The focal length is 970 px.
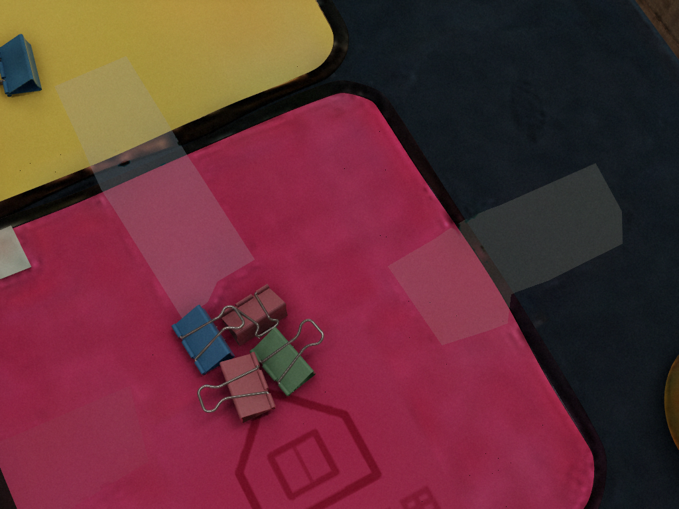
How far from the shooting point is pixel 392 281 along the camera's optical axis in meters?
0.554

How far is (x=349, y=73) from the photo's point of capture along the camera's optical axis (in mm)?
606

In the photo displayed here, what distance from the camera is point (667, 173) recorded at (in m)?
0.602

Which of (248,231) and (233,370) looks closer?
(233,370)

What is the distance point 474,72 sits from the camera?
0.616 metres

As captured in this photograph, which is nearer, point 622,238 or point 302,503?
point 302,503

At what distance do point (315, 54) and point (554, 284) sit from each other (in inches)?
7.99

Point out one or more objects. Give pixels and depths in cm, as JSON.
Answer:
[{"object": "green binder clip", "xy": [287, 378], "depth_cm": 51.9}, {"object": "pink binder clip", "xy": [264, 307], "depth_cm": 52.7}, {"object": "blue binder clip", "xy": [16, 77], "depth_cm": 56.7}]

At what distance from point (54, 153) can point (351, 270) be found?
18.4cm

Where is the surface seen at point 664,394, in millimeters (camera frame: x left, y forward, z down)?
(-183, 547, 78)

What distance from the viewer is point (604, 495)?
524 mm

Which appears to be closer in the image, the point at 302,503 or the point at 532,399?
the point at 302,503

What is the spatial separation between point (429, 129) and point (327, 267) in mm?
113

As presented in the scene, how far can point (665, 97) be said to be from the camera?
0.623 meters

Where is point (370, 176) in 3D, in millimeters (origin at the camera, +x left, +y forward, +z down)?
(-18, 577, -46)

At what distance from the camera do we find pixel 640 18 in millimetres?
645

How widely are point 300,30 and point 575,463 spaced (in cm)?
30.7

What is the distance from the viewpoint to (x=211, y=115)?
58.1cm
